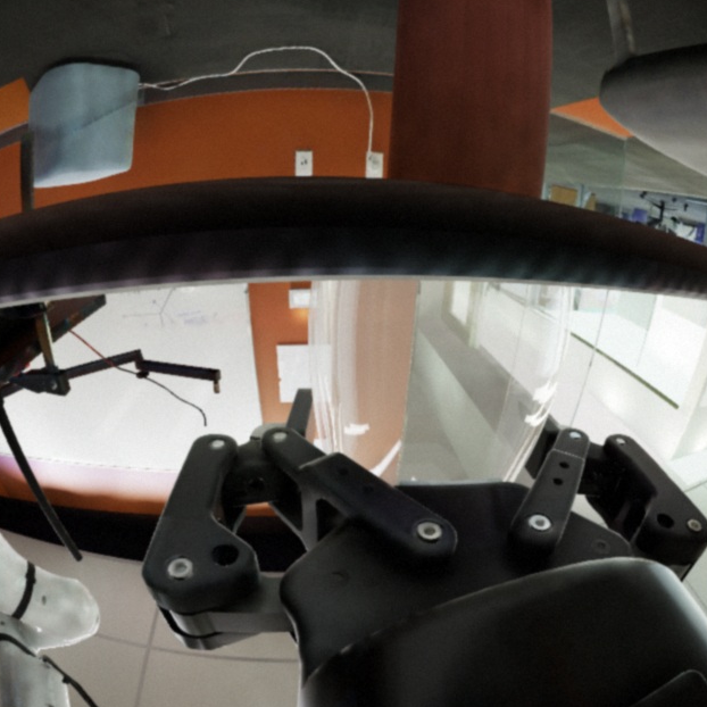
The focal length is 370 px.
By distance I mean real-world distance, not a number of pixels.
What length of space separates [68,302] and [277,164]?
51.05 inches

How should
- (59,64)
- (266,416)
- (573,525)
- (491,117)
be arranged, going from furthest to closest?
(266,416), (59,64), (573,525), (491,117)

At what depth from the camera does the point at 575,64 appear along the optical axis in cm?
86.0

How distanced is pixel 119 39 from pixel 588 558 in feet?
4.835

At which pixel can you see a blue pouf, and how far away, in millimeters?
[93, 98], 845 millimeters

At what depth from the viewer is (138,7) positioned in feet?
1.853

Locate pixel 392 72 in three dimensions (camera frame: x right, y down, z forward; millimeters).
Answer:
(170, -1233, 1296)

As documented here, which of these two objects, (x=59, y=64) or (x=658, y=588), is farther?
(x=59, y=64)

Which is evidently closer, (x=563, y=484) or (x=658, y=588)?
(x=658, y=588)

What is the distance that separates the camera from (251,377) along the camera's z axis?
1.838 metres

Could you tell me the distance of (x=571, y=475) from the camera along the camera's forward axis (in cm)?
8.3

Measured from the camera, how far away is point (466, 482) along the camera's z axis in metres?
0.094

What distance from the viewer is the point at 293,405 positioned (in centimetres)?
13.6

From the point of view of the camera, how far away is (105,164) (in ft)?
3.296

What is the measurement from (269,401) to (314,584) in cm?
192.0

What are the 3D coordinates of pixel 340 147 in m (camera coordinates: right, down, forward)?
(-0.058, -0.903, 1.453)

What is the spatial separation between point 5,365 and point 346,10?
1183 millimetres

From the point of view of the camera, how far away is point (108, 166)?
1025mm
